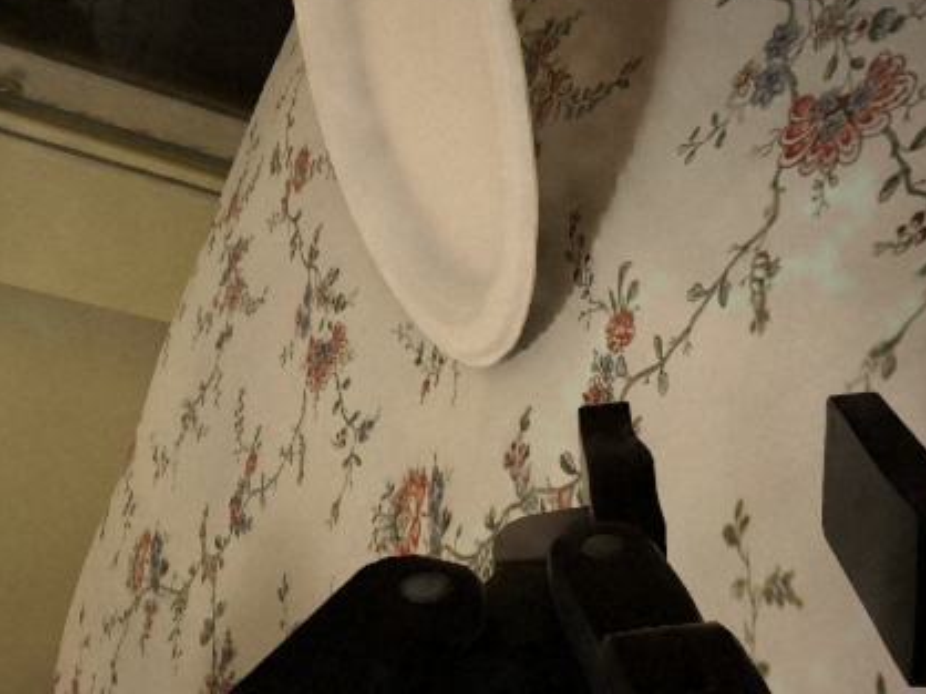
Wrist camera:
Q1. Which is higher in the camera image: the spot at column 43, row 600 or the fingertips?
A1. the fingertips

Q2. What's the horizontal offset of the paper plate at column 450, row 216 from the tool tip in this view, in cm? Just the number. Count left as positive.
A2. 4.6

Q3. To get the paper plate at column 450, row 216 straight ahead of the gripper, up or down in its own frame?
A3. down

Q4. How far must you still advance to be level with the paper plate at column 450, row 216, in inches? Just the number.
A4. 13.0

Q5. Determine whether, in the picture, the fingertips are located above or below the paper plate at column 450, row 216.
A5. below

